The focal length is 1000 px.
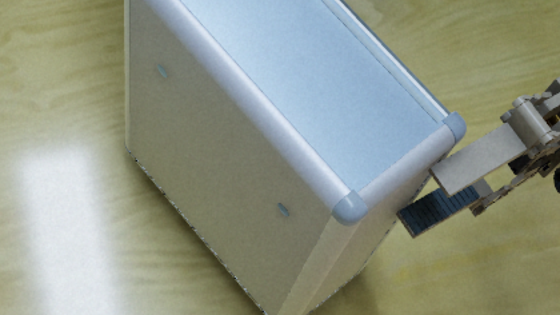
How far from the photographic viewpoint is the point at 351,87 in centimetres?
58.7

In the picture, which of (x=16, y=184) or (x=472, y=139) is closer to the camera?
(x=16, y=184)

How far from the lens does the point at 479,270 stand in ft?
2.885

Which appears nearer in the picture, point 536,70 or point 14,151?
point 14,151

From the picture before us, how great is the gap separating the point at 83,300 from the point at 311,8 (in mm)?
341

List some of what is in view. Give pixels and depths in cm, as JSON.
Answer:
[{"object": "rectangular box", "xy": [244, 64], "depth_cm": 58.3}]

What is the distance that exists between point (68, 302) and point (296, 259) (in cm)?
23.7

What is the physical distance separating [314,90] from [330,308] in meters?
0.309

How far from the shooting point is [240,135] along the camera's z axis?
0.612 metres

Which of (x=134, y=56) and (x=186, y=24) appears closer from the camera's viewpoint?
(x=186, y=24)

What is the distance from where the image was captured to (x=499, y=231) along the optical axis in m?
0.897

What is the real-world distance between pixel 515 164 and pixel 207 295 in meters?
0.291

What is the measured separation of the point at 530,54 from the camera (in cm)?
97.6

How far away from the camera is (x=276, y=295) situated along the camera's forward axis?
0.750 m

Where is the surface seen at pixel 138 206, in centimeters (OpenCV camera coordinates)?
(-12.1, 4.1, 84.9)

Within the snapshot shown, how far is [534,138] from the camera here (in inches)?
23.45

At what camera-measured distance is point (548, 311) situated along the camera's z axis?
0.875 m

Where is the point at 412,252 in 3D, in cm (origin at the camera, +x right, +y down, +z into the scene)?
(11.5, 8.3, 87.5)
